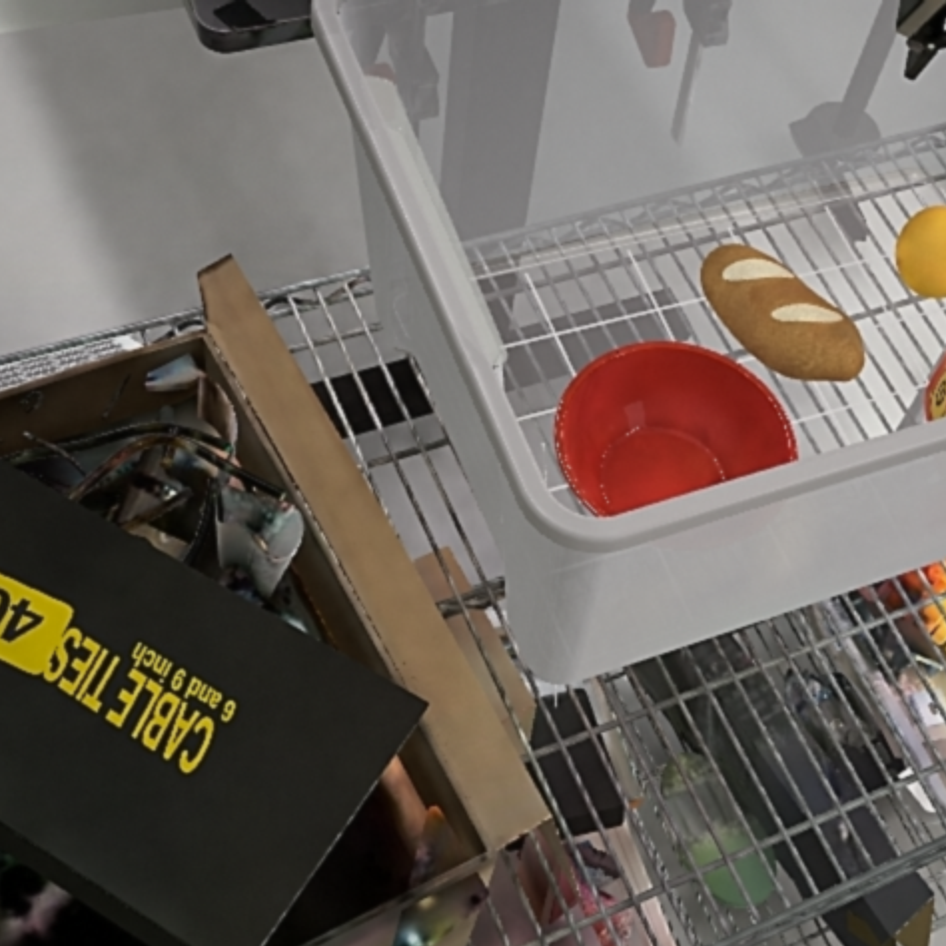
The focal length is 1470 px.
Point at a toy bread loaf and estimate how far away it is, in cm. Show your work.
Position in the image: (739, 298)
Edges: (704, 260), (854, 378)
Apparent size = √((854 − 704)² + (378 − 260)²) = 191 px
Actual size ≈ 13.7 cm
Depth = focal length × actual size / apparent size = 1470 × 13.7 / 191 = 105.4 cm
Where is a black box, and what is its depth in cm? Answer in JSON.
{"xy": [122, 735], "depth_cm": 58.6}
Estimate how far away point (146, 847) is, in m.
0.563
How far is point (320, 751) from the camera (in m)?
0.620
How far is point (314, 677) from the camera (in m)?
0.640
